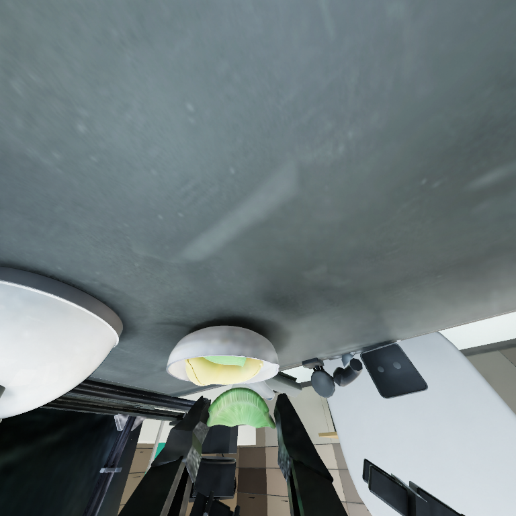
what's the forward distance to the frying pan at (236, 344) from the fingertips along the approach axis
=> Around 0.045 metres.
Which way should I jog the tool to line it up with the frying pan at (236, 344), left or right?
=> Left.
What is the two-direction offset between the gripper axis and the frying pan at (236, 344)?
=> Left: 0.011 metres, then down: 0.011 metres.
